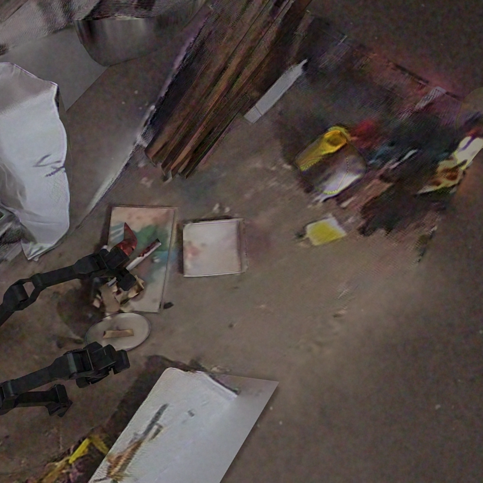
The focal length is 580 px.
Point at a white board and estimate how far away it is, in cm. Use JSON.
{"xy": [185, 410], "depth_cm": 205.3}
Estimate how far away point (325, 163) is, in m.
2.511
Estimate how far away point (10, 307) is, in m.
1.922
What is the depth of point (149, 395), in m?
2.067
